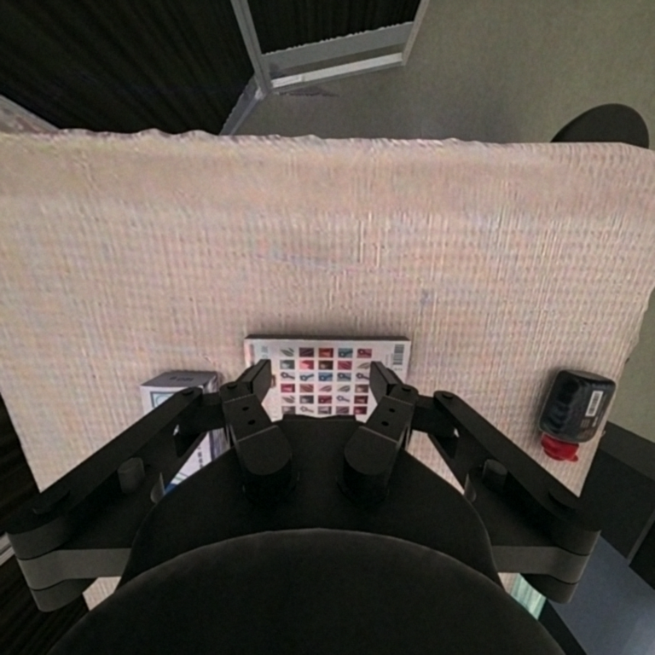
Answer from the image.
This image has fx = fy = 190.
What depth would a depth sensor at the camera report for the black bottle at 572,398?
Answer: 20 cm.
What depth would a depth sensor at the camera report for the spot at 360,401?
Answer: 21 cm.
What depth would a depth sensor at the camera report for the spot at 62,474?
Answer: 24 cm.
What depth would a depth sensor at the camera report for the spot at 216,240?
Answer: 19 cm.
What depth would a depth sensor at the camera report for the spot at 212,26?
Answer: 50 cm.
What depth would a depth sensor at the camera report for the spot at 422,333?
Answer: 21 cm.
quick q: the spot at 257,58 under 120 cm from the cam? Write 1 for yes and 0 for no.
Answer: 1
